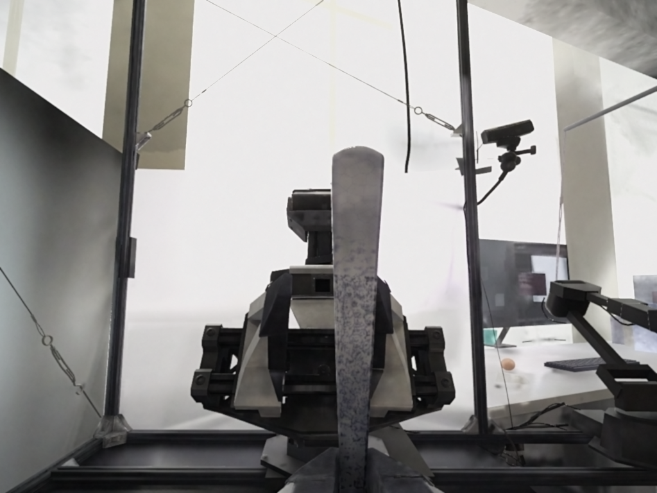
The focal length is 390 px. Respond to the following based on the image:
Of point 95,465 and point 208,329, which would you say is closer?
point 208,329

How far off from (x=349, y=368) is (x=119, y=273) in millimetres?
803

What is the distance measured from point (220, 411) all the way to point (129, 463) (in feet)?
1.919

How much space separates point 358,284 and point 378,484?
2.19 inches

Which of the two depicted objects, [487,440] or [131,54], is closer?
[487,440]

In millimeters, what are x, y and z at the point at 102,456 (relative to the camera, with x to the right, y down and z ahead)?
(-406, 378, 694)

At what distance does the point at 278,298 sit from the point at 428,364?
11.7 centimetres

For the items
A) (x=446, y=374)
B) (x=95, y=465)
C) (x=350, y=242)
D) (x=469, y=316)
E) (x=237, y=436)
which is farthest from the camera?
(x=469, y=316)

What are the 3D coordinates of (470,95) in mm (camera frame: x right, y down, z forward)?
(312, -331, 848)

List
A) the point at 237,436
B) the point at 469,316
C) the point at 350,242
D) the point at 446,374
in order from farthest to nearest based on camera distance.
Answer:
the point at 469,316 → the point at 237,436 → the point at 446,374 → the point at 350,242

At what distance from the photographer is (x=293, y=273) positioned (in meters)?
0.326

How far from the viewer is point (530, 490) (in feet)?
1.933

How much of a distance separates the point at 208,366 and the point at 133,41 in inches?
34.37

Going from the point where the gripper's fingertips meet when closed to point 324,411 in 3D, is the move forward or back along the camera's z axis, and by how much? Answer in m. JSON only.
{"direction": "forward", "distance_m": 0.106}

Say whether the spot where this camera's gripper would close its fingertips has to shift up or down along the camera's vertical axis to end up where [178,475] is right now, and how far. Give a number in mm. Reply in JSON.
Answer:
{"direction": "down", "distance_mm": 280}

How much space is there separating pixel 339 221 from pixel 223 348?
16.2 cm

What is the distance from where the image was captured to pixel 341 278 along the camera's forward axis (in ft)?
0.383

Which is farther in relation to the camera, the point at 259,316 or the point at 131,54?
the point at 131,54

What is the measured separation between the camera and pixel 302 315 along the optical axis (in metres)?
0.312

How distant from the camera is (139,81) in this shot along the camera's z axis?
840 mm

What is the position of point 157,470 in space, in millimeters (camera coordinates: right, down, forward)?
(-263, 346, 594)

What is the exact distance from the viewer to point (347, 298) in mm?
117

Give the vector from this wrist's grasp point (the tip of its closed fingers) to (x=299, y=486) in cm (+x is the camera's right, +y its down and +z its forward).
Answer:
(-1.5, -1.0, -3.3)

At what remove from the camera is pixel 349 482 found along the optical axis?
120 mm

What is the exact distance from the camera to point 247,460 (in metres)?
0.684

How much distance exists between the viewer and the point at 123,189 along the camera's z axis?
2.651 feet

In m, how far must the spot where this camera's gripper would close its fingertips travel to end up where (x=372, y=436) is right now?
0.641
